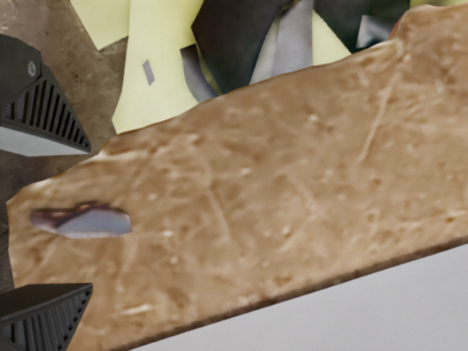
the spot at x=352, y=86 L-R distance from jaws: Right 131 mm.
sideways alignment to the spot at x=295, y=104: Right 99 mm.
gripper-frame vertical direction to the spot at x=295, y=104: Up.
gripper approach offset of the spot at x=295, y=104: 68 mm.
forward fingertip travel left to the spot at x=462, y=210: 75 mm.
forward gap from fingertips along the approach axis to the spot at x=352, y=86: 71 mm.
